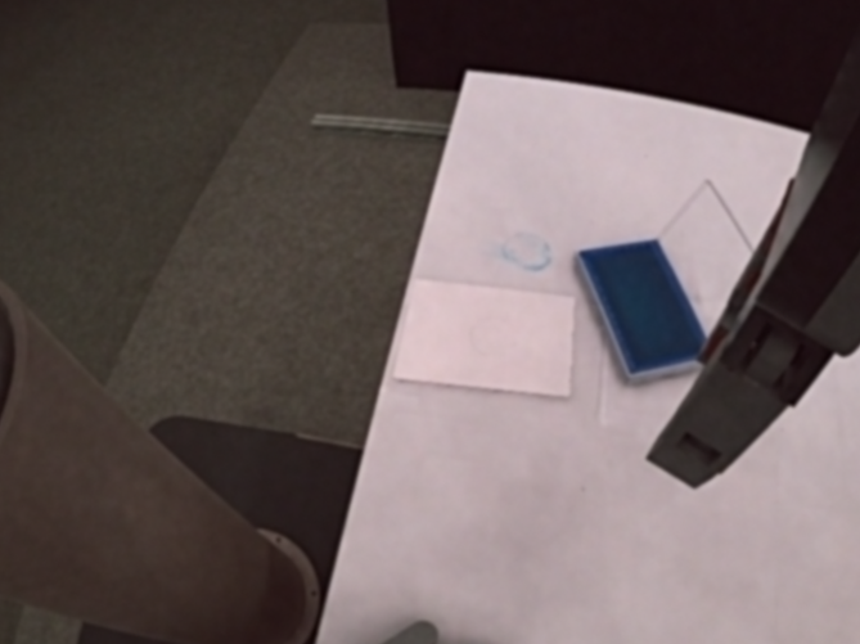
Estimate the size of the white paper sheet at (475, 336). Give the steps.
Real size ≈ 14.6 cm
Edge pixels: (403, 328), (571, 347)
Size in pixels = √((571 − 403)² + (347 − 328)²) = 169 px
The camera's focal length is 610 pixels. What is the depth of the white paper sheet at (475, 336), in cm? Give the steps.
Depth = focal length × real size ÷ size in pixels = 610 × 14.6 ÷ 169 = 52.7 cm
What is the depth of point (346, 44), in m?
1.811
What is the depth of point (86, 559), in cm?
29.5
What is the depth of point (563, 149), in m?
0.632
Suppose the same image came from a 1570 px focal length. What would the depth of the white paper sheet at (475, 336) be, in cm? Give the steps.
Depth = focal length × real size ÷ size in pixels = 1570 × 14.6 ÷ 169 = 135.6 cm
